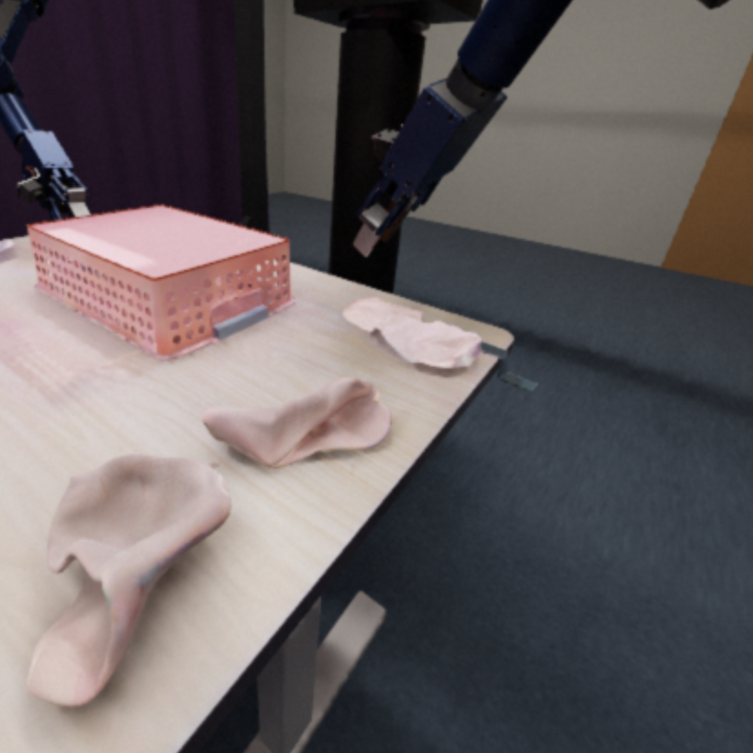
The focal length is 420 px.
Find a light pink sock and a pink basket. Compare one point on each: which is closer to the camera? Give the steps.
Light pink sock: pixel (350, 409), depth ~ 35.5 cm
Pink basket: pixel (163, 248), depth ~ 47.4 cm
Compare the depths: 35.5 < 47.4
Closer to the camera: light pink sock
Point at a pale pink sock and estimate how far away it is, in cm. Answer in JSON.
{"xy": [414, 340], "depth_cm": 45.3}
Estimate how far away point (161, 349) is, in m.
0.419
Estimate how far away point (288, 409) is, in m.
0.306
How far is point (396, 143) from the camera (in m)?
0.361
